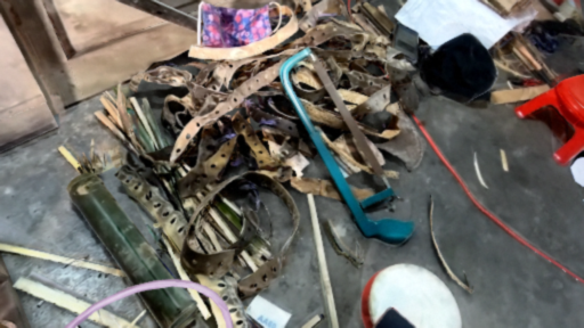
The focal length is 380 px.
The offset in depth of the teal hacksaw seen at (396, 229) relative to the point at (388, 284) is 4.1 in.
The distance between the lens and the green bamboo tube seen at (143, 268) is 23.0 in.
A string stretched from the teal hacksaw seen at (396, 229) to the curled perforated strip seen at (185, 254) would measure 16.7 in.
The distance separating the green bamboo tube seen at (143, 268) and the floral cloth face mask seen at (252, 21) is roughly 22.0 in.
